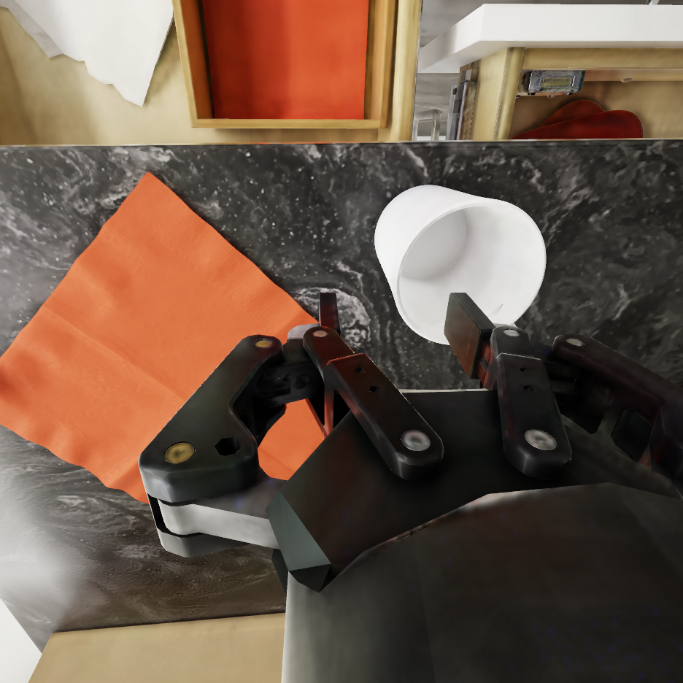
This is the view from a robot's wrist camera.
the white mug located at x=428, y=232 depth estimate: 24.7 cm
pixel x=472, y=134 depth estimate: 32.9 cm
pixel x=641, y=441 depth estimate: 11.2 cm
